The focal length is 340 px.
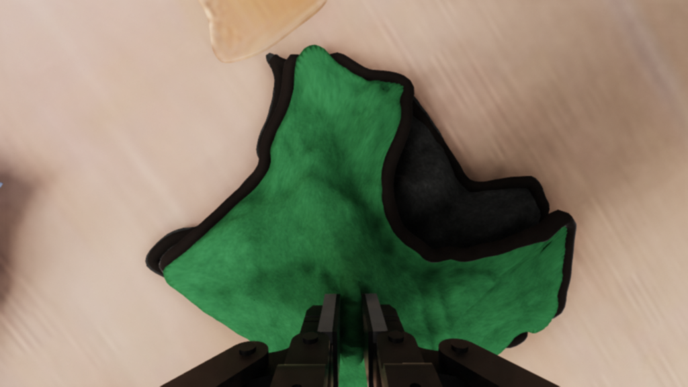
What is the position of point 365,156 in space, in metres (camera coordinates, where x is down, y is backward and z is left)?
(-0.020, -0.179, -0.011)

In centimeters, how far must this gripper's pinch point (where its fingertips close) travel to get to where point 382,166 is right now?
7.7

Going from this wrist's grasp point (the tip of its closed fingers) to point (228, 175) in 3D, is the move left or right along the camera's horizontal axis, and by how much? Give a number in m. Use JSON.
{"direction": "left", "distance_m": 0.073}

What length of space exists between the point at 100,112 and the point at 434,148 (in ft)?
0.644

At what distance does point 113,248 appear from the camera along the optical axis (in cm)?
21.0

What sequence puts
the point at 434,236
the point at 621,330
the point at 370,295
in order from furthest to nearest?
the point at 621,330, the point at 434,236, the point at 370,295

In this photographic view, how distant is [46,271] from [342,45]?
22.7 cm

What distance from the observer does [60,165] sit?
0.672 ft

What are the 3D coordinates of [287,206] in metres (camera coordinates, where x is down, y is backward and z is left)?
(0.007, -0.179, 0.030)

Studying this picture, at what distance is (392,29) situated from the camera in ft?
0.652

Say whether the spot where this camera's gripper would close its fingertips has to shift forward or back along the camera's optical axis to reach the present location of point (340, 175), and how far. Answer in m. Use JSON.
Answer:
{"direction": "forward", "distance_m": 0.035}

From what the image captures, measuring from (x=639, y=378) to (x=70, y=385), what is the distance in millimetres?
363

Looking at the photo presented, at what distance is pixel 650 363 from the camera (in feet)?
0.714

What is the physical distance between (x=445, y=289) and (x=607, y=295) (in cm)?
12.1

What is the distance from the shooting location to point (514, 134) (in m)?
0.204

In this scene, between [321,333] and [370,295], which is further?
[370,295]

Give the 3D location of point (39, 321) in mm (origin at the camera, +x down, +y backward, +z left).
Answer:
(80, -214, 190)

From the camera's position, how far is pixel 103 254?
0.210m

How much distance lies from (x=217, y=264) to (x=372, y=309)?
0.094 m

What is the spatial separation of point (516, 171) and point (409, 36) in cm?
10.2

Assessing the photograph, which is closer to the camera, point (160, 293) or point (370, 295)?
point (370, 295)

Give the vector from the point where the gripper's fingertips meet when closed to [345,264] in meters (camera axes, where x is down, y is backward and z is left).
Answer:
(-0.023, -0.009, 0.002)

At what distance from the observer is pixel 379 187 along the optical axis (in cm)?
17.2

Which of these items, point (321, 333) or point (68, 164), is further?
point (68, 164)

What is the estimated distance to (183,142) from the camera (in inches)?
8.03

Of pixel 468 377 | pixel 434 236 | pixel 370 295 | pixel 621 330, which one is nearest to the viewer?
pixel 468 377

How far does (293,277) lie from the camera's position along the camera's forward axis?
17.9cm
